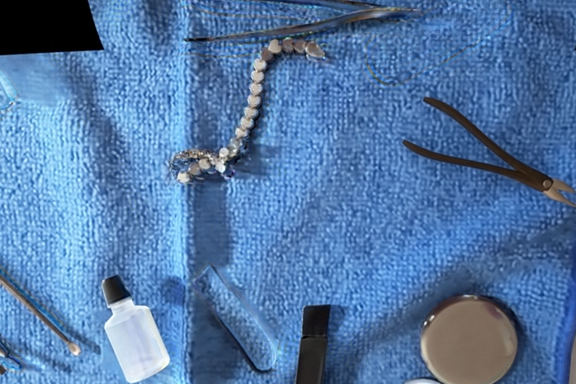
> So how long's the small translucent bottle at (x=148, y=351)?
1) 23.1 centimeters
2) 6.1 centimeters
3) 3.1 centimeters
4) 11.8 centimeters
3
